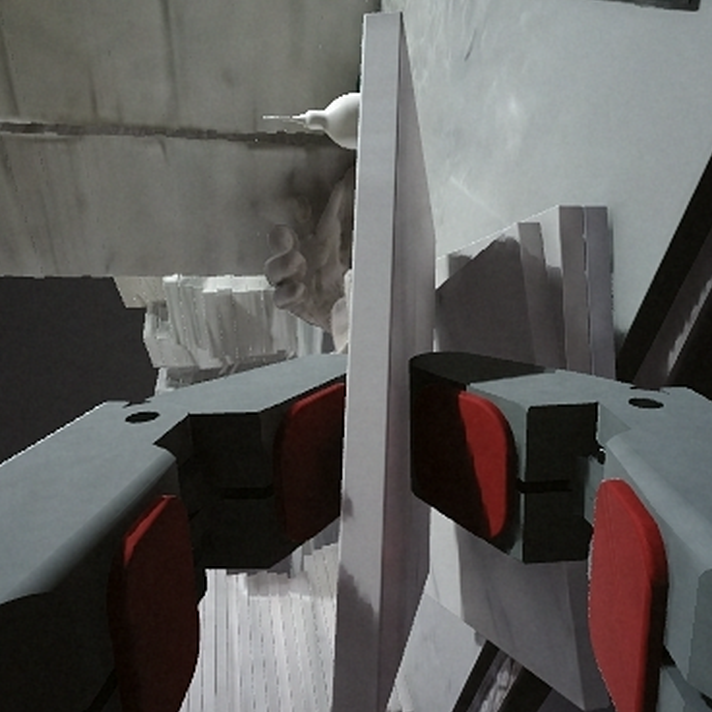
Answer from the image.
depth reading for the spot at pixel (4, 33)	46.2 centimetres
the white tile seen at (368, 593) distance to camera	11.2 centimetres
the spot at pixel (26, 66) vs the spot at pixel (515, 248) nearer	The spot at pixel (515, 248)
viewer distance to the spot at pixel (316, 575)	55.2 centimetres
